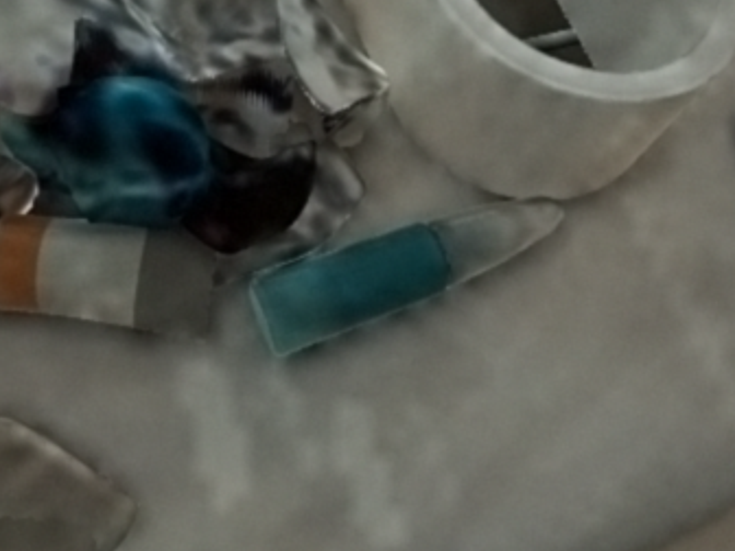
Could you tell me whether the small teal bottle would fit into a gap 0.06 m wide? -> yes
